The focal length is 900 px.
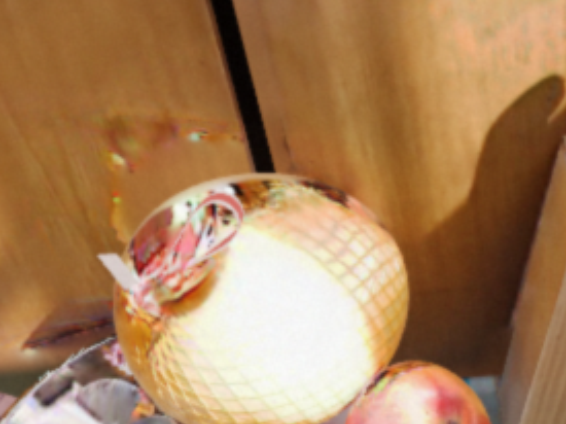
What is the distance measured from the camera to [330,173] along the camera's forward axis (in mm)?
538

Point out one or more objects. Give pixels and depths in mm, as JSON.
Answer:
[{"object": "round yellow ball", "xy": [297, 328], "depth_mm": 443}]

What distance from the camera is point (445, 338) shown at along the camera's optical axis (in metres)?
0.625

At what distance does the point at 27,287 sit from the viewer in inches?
25.66

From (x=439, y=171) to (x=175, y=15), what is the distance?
177 mm

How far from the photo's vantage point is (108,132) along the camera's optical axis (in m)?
0.557

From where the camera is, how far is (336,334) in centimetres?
45.4

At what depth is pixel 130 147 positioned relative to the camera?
22.16 inches

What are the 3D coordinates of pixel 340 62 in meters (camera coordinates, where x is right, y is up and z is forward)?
(0.032, 0.081, 0.489)

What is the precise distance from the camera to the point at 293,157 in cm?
53.2

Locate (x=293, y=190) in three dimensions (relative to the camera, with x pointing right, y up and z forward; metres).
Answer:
(0.006, 0.012, 0.488)

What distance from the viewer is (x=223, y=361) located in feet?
1.447
